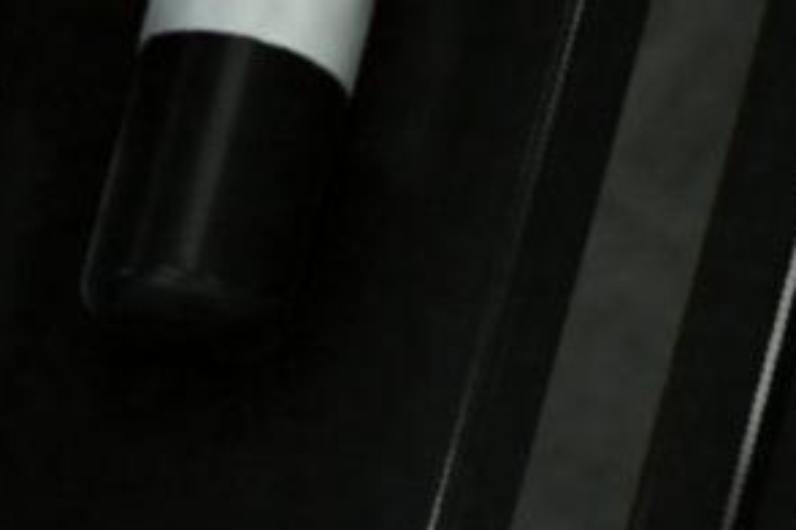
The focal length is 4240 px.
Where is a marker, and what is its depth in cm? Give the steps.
Pixel: (231, 201)
Endpoints: (119, 139), (322, 190)
Apparent span = sqrt((322 - 119)^2 + (190 - 139)^2) = 209 px
Actual span: about 1.7 cm
Depth = focal length * actual span / apparent span = 4240 * 1.7 / 209 = 34.5 cm
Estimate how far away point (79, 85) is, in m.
0.368
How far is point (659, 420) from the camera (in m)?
0.662
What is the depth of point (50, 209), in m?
0.366
